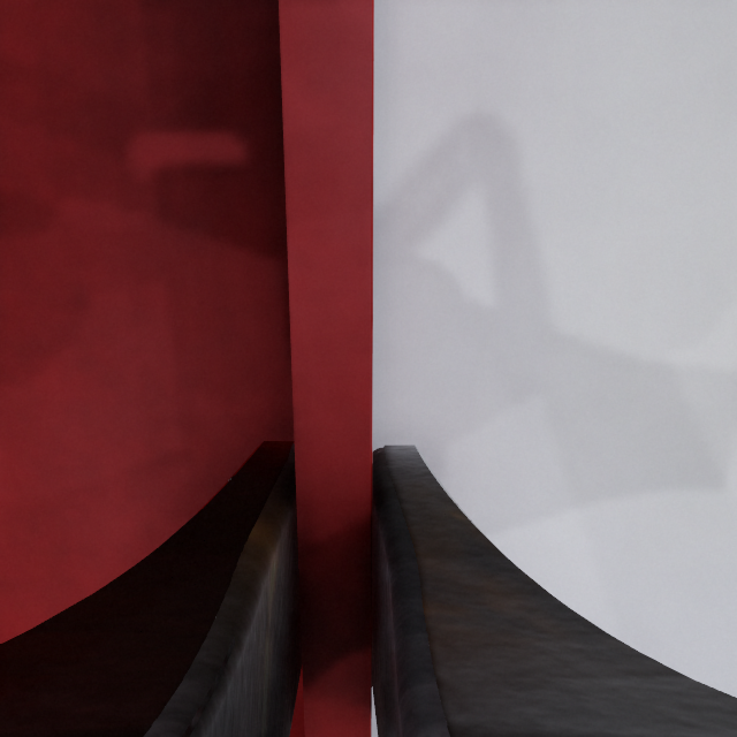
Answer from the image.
Query: With point x=445, y=591 as zero, what's the depth of point x=47, y=2? Use meters.
Result: Around 0.032 meters deeper.
Query: With point x=273, y=610 as zero, what's the depth of point x=6, y=52? Use meters.
Result: Around 0.025 meters deeper.
Query: With point x=333, y=95 as zero, what's the depth of point x=136, y=99? Use meters.
Result: Around 0.034 meters deeper.
Query: What's the depth to point x=253, y=706? Use meters.
Result: The depth is 0.069 meters.
